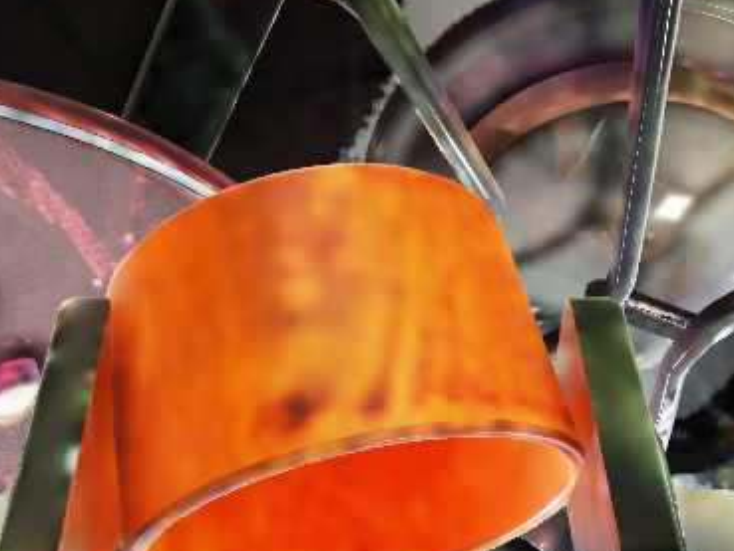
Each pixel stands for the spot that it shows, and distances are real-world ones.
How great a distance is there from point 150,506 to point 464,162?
0.453ft

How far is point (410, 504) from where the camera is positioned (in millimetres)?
164

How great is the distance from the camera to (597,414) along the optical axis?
12.9 centimetres

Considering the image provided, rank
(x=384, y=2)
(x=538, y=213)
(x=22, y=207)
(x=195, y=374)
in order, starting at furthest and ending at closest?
1. (x=538, y=213)
2. (x=22, y=207)
3. (x=384, y=2)
4. (x=195, y=374)

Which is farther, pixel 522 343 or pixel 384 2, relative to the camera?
pixel 384 2

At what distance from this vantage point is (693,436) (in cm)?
39.1

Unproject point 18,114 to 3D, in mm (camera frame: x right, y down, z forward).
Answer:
(-53, -25, 188)

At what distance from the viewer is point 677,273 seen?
301mm

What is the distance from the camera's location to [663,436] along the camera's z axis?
1.004 ft

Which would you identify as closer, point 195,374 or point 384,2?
point 195,374

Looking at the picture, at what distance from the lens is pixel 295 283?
0.125 metres

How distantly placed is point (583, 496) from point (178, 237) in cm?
5.3

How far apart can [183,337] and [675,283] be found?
200mm

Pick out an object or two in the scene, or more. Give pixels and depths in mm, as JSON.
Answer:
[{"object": "orange measuring cup", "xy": [333, 307], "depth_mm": 124}]

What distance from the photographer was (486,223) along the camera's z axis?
0.142 meters

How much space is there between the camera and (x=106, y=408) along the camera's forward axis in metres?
0.138

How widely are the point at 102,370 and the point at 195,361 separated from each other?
17 millimetres

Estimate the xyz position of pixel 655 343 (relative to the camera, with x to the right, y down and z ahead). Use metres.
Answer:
(0.075, 0.018, 0.321)
